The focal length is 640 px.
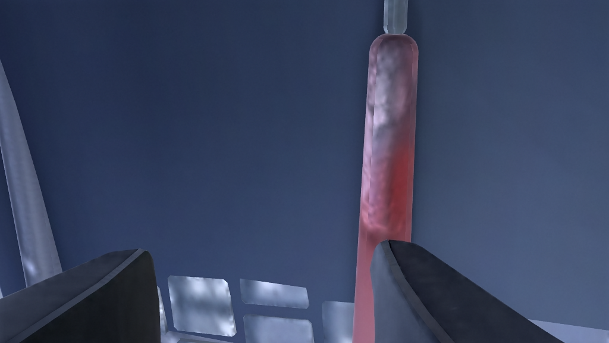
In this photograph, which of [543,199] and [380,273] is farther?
[543,199]

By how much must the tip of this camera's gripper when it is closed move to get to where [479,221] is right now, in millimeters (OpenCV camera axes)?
(37, -5, 42)

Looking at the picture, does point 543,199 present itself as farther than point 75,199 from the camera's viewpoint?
No

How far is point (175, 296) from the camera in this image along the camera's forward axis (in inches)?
6.09

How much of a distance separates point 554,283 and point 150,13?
94 millimetres

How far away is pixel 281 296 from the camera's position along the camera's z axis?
142 mm

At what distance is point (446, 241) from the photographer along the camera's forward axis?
4.81 inches

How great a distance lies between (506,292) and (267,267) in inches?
1.98

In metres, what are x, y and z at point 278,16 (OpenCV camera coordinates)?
(-0.005, -0.029, 0.120)

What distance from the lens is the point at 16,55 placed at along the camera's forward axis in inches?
5.84

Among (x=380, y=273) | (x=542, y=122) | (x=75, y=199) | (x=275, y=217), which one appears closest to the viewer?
(x=380, y=273)

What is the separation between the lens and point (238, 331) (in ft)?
0.496

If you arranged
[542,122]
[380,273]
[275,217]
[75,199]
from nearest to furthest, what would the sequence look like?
1. [380,273]
2. [542,122]
3. [275,217]
4. [75,199]

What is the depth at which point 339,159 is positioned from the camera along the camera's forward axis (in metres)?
0.125

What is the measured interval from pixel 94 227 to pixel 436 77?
9.3 cm

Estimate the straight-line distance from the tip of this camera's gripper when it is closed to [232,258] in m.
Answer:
0.069

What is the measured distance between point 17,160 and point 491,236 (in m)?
0.113

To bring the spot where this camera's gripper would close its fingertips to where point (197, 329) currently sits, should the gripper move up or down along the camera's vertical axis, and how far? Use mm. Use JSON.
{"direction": "down", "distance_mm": 24}

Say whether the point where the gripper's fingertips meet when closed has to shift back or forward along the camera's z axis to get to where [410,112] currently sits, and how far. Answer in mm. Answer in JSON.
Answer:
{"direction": "forward", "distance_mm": 31}

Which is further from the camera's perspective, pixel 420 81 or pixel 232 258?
pixel 232 258

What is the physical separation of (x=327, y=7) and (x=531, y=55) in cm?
3.6

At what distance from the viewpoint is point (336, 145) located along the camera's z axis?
12.4 centimetres

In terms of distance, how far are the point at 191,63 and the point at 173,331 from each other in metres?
0.069

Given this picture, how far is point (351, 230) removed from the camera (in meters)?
0.130

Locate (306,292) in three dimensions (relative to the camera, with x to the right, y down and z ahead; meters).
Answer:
(0.000, 0.026, 0.139)

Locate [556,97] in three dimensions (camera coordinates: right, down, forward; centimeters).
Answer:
(4.1, -1.2, 10.6)

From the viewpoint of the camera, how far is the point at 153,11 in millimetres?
130
